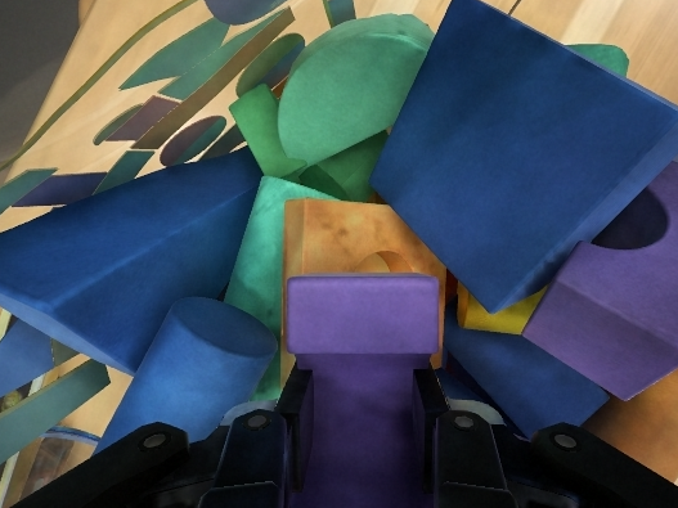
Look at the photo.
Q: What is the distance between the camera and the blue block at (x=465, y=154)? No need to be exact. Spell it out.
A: Thirteen centimetres.
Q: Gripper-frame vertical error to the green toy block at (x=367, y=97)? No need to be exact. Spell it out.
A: Nine centimetres up.
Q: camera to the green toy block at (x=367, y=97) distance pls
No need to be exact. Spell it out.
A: Fourteen centimetres.
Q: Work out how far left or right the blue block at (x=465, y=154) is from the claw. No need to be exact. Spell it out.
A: Three centimetres right.
